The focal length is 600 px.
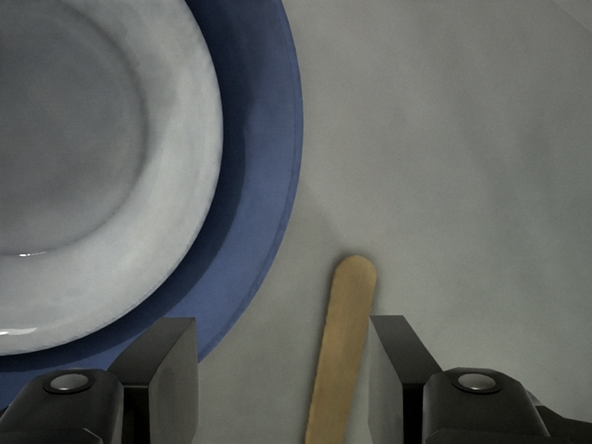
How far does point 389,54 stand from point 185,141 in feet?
0.287

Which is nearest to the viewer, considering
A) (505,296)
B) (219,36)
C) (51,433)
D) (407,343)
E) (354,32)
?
(51,433)

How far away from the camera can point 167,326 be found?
10.7 centimetres

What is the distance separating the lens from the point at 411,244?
23.8 cm

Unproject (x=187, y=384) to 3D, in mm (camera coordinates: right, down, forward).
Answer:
(-19, 28, 105)

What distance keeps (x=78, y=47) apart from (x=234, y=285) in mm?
97

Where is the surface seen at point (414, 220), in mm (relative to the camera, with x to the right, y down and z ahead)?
(47, -1, 237)

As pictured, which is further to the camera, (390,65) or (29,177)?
(390,65)

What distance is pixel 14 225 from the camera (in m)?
0.205

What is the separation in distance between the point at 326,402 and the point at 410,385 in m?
0.169

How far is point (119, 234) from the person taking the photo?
20.2 cm

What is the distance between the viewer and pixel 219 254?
191 millimetres

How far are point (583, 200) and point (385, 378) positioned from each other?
19.2cm

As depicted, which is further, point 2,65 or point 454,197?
point 454,197

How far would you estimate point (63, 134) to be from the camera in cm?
20.3

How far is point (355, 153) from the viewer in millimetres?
229

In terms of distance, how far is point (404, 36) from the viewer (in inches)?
8.86
